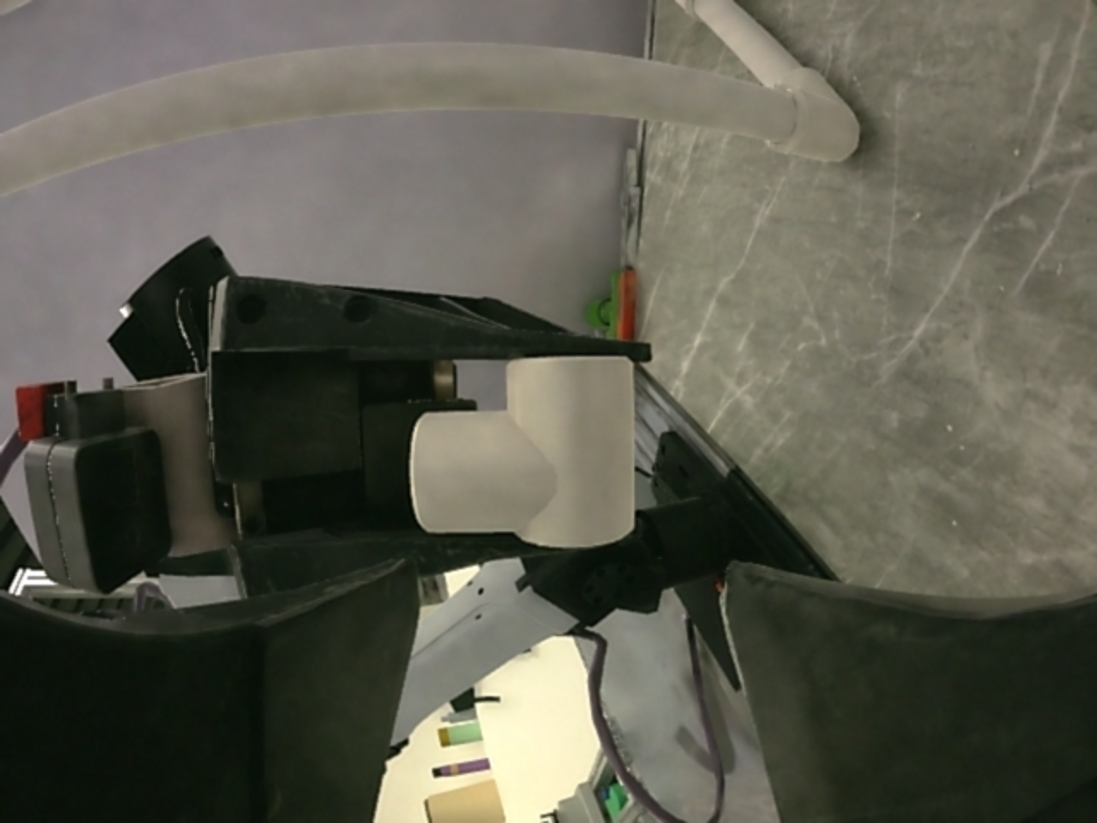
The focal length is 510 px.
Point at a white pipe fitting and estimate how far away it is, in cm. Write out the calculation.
Position in the image: (520, 487)
Endpoints: (411, 451), (633, 451)
Size in the image = 633 - 411 = 222 px
Real size ≈ 5.6 cm
Depth = focal length × real size / size in the image = 510 × 5.6 / 222 = 12.9 cm
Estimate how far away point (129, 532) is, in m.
0.108
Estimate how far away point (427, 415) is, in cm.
13.4
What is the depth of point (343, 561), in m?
0.138
